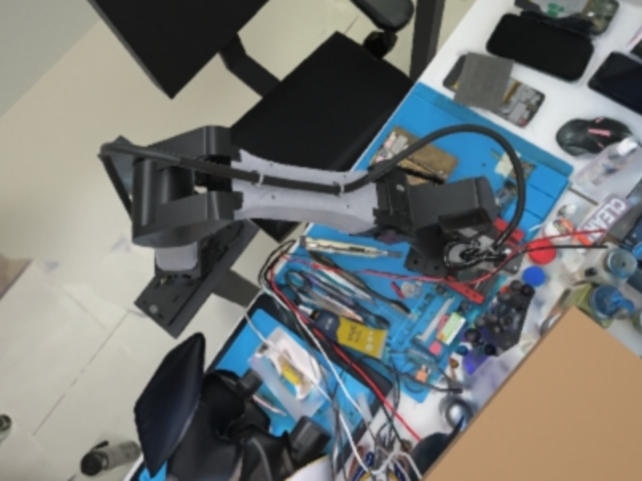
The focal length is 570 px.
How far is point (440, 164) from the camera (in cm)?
92.3
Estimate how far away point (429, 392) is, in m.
0.835
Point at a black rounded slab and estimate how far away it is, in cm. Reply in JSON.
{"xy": [526, 42], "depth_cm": 95.2}
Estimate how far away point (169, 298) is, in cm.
91.3
